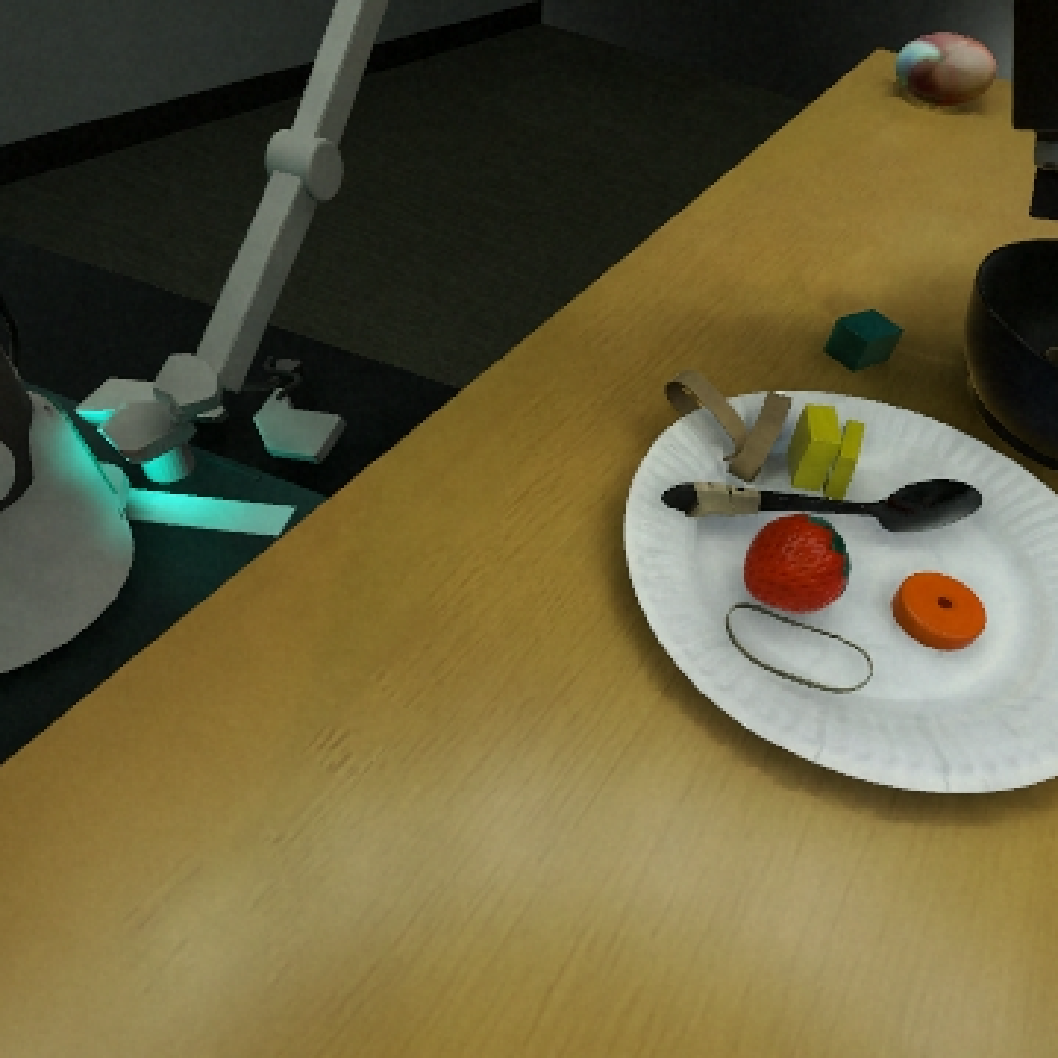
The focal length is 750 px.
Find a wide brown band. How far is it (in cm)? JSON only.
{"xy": [753, 459], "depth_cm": 37.3}
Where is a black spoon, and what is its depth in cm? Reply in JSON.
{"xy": [909, 515], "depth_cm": 34.9}
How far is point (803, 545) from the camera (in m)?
0.300
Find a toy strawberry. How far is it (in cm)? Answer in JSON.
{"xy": [777, 574], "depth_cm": 30.2}
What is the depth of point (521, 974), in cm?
22.8
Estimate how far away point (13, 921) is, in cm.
22.5
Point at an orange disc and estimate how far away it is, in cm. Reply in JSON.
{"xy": [950, 601], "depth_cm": 32.5}
